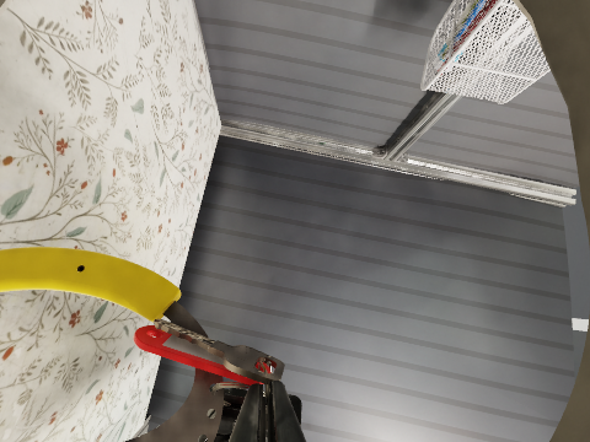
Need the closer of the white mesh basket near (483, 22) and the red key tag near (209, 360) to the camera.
The red key tag.
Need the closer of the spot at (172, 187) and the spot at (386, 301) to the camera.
The spot at (172, 187).
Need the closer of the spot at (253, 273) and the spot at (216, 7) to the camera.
The spot at (216, 7).
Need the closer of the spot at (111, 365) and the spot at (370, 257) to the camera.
The spot at (111, 365).
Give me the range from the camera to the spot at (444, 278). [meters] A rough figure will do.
0.78 metres.
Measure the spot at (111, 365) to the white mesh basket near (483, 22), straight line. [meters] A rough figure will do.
0.60 metres.
